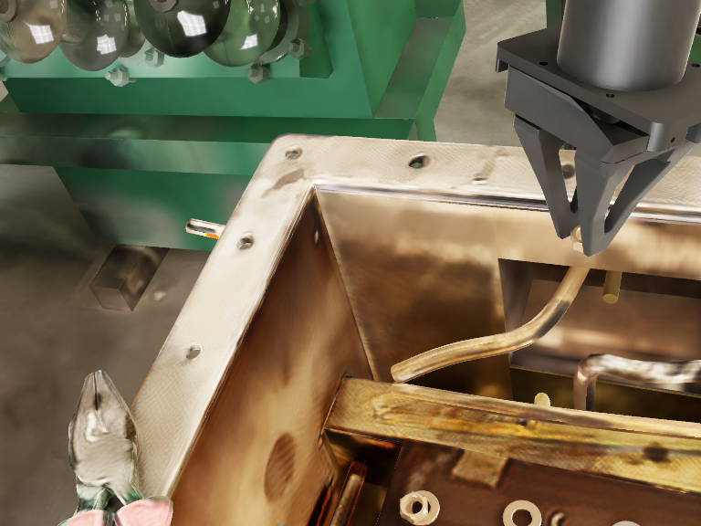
range to the pink handled pliers at pixel (x=96, y=458) ... 16.4 inches
measured depth of the spot at pixel (x=134, y=422) ... 17.3 inches
the spot at pixel (x=677, y=413) z-depth ... 22.9 inches
